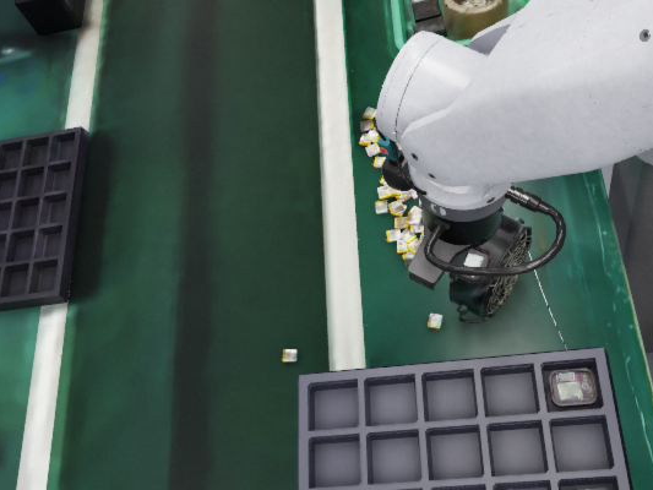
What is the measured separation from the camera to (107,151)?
4.292ft

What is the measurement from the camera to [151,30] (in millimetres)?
1413

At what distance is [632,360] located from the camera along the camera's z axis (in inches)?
38.06

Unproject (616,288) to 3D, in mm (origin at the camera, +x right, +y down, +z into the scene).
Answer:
(354, 53, 1011)

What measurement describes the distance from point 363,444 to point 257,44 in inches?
30.36

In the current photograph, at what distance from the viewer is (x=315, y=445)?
2.666 ft

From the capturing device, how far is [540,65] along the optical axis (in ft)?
1.412

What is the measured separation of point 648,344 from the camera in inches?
58.13

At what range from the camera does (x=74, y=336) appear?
45.79 inches

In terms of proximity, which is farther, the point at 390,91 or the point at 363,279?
the point at 363,279

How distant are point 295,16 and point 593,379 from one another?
82.1 cm

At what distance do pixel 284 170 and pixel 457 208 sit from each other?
25.05 inches

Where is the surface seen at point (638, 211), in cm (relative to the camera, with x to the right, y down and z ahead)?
(39.9, -4.3, 105.9)

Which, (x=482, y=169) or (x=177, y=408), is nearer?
(x=482, y=169)

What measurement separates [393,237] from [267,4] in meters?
0.513

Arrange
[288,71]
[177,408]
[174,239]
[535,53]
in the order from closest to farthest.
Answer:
[535,53]
[177,408]
[174,239]
[288,71]

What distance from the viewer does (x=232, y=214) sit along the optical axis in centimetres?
120.0
